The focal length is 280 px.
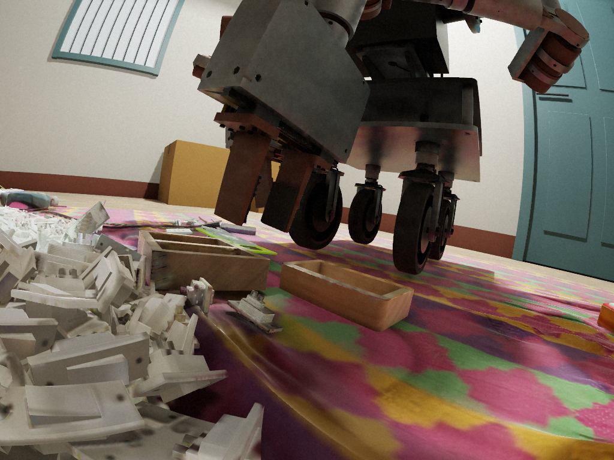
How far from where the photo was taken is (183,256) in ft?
0.88

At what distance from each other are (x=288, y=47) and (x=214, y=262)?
8.98 inches

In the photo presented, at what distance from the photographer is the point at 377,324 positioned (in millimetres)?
270

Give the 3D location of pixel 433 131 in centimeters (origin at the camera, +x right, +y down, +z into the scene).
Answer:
(22.1, -17.3, 42.9)

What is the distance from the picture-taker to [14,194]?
0.49 m

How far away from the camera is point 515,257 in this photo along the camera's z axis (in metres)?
1.26

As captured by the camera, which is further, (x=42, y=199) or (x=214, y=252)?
(x=42, y=199)

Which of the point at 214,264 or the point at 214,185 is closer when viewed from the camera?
the point at 214,264

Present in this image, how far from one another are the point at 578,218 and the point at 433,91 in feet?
4.50

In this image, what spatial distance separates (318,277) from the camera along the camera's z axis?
0.33 meters

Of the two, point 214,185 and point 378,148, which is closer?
point 378,148

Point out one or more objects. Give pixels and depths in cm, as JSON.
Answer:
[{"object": "empty wooden box", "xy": [394, 300], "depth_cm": 28.0}, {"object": "white switch", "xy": [199, 290], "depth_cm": 21.8}]

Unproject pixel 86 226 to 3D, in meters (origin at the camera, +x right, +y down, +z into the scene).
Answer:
(-0.238, -0.004, 0.233)

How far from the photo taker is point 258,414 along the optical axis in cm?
9.0

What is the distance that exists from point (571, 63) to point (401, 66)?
484mm

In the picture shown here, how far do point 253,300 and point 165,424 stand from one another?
168mm

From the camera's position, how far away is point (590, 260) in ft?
3.04

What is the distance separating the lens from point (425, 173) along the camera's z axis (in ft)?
1.59
